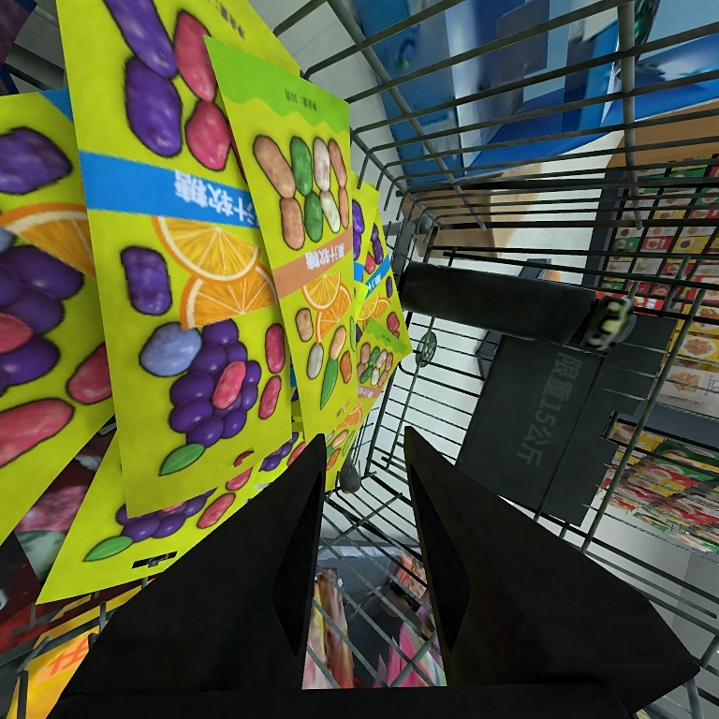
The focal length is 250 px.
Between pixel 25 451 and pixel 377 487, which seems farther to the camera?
pixel 377 487

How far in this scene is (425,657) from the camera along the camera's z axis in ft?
2.706

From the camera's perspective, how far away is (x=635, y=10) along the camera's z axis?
0.453 m

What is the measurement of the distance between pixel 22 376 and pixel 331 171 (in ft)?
0.574

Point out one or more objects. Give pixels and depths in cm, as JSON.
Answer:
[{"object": "grey wire shopping cart", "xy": [564, 411], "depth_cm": 30.5}, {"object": "black cylinder", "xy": [528, 298], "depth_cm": 26.3}]

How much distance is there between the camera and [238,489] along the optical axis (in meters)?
0.193

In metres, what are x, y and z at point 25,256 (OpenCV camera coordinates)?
(-0.110, -0.034, 0.082)

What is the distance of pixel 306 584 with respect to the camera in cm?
7.8

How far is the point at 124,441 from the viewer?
0.106 metres

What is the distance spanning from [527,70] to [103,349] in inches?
40.99

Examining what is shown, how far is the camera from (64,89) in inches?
3.35

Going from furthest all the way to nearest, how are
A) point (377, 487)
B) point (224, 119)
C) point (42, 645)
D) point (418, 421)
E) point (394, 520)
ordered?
1. point (394, 520)
2. point (418, 421)
3. point (377, 487)
4. point (42, 645)
5. point (224, 119)

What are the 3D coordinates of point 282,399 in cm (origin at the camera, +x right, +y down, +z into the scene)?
(-5.5, 2.9, 17.9)

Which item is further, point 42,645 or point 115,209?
point 42,645

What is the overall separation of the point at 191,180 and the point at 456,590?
0.170 m

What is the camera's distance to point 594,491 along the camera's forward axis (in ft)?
0.977

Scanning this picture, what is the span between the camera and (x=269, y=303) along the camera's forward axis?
148 mm

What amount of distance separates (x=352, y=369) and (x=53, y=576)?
0.221 metres
